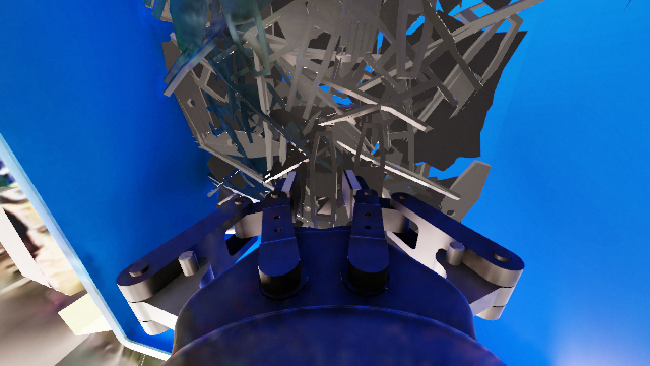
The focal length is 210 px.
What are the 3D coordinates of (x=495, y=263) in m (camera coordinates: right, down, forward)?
(0.056, 0.026, 0.068)

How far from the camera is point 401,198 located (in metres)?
0.109

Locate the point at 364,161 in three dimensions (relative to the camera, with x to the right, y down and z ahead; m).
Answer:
(0.031, -0.018, 0.166)

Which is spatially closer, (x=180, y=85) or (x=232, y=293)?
(x=232, y=293)

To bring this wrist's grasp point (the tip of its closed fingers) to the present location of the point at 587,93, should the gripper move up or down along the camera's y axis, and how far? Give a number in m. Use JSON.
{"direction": "up", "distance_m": 0.042}

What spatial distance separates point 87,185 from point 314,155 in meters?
0.144

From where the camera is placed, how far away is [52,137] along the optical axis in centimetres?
11.2

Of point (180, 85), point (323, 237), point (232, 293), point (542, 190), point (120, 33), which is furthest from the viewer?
point (180, 85)

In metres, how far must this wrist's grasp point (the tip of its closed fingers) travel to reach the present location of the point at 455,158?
0.106

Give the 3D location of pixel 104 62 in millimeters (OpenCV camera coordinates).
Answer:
(-141, -77, 132)

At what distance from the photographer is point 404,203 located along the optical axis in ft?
0.342

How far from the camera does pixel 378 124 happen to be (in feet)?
0.473

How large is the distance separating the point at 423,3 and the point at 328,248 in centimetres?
13.7

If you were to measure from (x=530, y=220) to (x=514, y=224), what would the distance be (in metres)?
0.013

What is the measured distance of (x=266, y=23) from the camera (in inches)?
5.30

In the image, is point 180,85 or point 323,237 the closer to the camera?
point 323,237

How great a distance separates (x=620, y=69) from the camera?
0.266 feet

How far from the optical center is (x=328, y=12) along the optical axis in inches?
5.02

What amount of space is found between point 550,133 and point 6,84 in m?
0.270

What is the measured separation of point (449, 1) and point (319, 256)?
16.3cm

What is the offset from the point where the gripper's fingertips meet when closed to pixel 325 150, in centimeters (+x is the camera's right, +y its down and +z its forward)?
(0.3, -2.9, 2.0)

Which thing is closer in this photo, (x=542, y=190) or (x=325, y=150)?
(x=542, y=190)

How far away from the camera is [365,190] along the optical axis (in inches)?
4.54

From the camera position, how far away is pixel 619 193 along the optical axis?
3.13 inches

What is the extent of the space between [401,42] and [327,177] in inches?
3.83

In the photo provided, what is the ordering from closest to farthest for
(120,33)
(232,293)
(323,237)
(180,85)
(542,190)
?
(232,293) → (323,237) → (542,190) → (120,33) → (180,85)

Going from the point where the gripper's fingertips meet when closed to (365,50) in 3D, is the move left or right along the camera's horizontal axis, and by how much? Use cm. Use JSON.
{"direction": "right", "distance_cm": 2.7}
